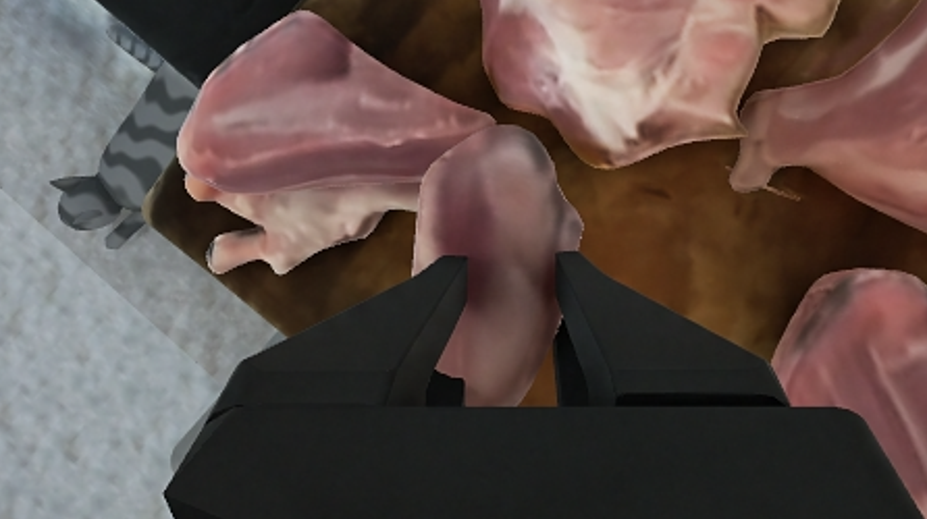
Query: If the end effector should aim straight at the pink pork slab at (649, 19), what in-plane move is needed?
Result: 38 millimetres right, 43 millimetres up.
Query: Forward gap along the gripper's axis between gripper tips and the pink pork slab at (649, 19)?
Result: Approximately 60 millimetres.
